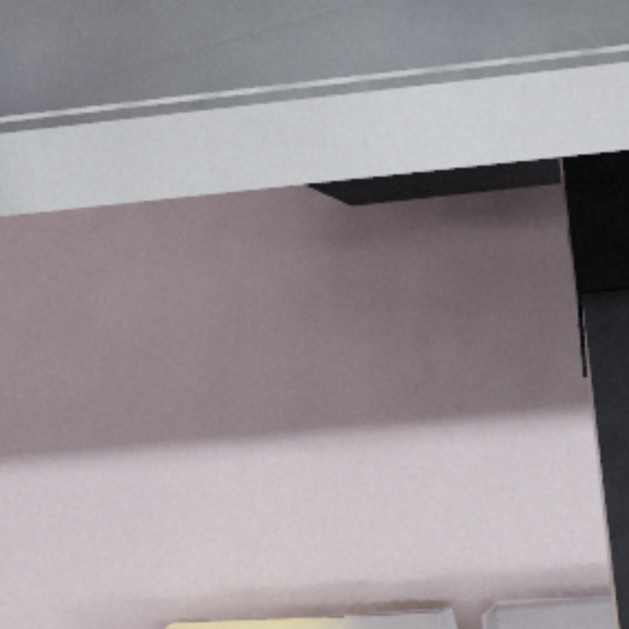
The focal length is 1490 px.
Distance of the surface at <605, 155> from camera < 13 inches? Answer: no
I'd like the distance from the camera to the surface at <610, 387>. Answer: The z-distance from the camera to the surface at <610, 387> is 27.5 inches.
Tell me the distance from the camera to the surface at <625, 457>. Answer: The depth of the surface at <625, 457> is 26.6 inches.
Distance, the surface at <590, 358> to the surface at <574, 162>? Answer: The surface at <574, 162> lies at a distance from the surface at <590, 358> of about 4.8 inches.
